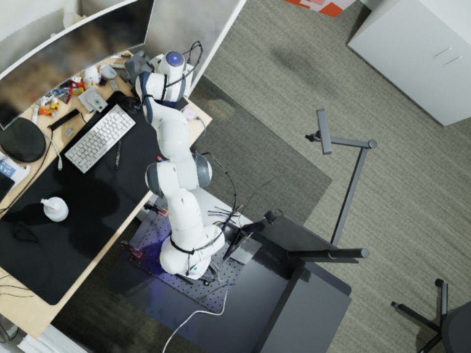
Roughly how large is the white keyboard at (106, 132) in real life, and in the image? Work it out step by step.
Physical size ~ 31.9 cm
Opposite edges: (74, 164), (126, 113)
Size in the image = sqrt((126 - 74)**2 + (164 - 113)**2) = 73 px
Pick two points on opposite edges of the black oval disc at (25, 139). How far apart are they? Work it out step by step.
Physical size ~ 17.1 cm
Opposite edges: (3, 149), (42, 132)
Size in the image = sqrt((42 - 3)**2 + (149 - 132)**2) = 43 px
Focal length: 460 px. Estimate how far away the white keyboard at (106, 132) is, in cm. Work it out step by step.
Distance = focal length * physical size / size in the image = 460 * 31.9 / 73 = 201.0 cm
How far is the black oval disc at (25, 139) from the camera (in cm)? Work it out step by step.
Distance = focal length * physical size / size in the image = 460 * 17.1 / 43 = 182.9 cm
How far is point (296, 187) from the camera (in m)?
3.024
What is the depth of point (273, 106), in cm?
308.6
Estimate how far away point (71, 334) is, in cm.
260.2
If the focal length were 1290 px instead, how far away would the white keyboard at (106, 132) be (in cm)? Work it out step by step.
Distance = focal length * physical size / size in the image = 1290 * 31.9 / 73 = 563.7 cm
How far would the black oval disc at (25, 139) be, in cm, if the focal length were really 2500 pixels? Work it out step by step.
Distance = focal length * physical size / size in the image = 2500 * 17.1 / 43 = 994.2 cm
